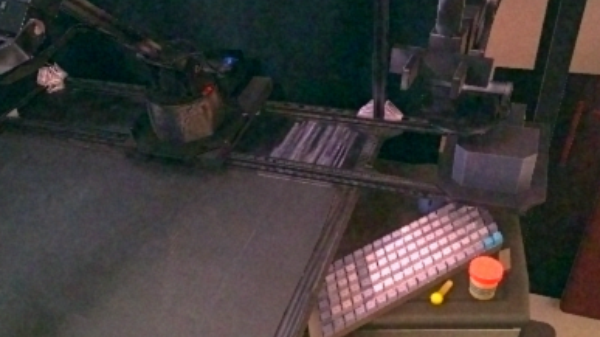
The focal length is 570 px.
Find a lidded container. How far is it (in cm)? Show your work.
Position in the image: (479, 288)
Edges: (486, 256), (486, 299)
Apparent size = 299 - 256 = 43 px
Real size ≈ 6.4 cm
Distance = focal length × real size / apparent size = 570 × 6.4 / 43 = 84.8 cm
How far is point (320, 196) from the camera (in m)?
0.909
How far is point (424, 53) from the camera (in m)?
0.577
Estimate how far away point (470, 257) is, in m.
0.892
